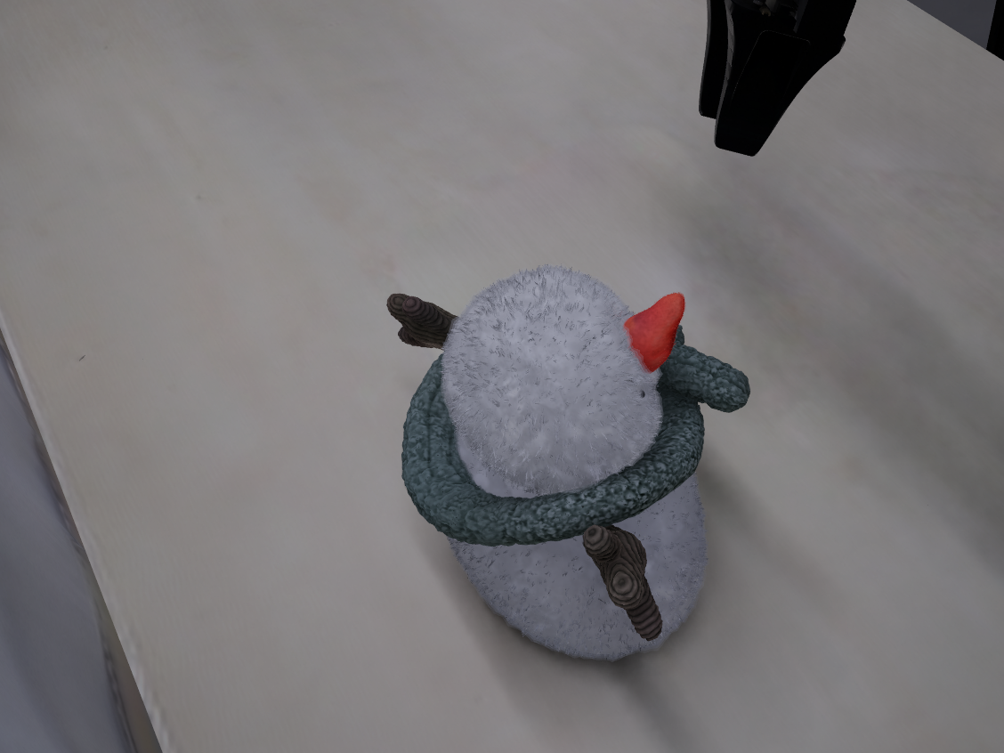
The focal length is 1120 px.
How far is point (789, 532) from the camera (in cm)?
60.9
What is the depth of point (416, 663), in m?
0.588
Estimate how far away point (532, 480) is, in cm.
48.5
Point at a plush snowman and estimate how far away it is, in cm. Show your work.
Position in the image: (508, 360)
Edge pixels: (529, 269), (574, 493)
Size in the image = sqrt((574 - 529)^2 + (493 - 269)^2) = 228 px
Physical size: about 9.8 cm
Depth = focal length * physical size / size in the image = 1120 * 9.8 / 228 = 48.1 cm
